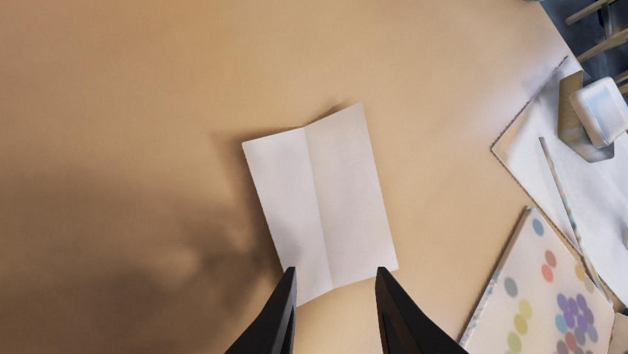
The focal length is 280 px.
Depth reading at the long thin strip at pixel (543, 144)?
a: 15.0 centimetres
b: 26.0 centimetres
b: 26.0 centimetres
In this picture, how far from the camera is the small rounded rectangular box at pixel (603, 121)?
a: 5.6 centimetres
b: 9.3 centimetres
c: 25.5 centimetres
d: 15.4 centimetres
c: 25.5 centimetres
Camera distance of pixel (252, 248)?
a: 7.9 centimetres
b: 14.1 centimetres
b: 14.1 centimetres
